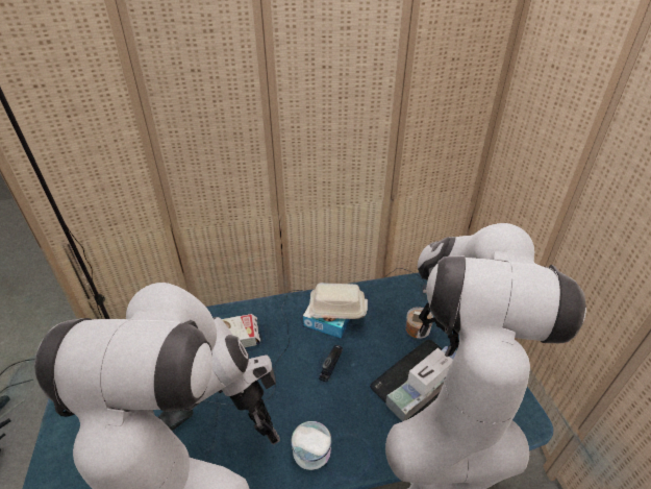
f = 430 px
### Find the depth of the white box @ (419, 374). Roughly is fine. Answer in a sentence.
The z-distance from the camera to the white box @ (419, 374) is 4 feet.

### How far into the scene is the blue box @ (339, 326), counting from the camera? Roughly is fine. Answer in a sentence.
The z-distance from the camera to the blue box @ (339, 326) is 5 feet.

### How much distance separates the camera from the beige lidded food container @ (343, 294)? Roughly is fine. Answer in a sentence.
The estimated depth of the beige lidded food container @ (343, 294) from the camera is 5 feet.

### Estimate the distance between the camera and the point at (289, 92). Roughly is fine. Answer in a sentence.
The distance from the camera to the point at (289, 92) is 5 feet.

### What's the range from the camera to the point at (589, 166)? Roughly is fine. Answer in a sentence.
The image puts the point at (589, 166) at a depth of 5 feet.

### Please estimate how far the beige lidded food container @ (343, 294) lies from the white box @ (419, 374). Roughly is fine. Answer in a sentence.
Going straight from the beige lidded food container @ (343, 294) to the white box @ (419, 374) covers 1 foot.

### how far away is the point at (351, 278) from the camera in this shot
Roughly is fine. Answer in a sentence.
From the lens, the point at (351, 278) is about 7 feet away.

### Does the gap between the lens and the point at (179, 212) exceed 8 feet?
nope

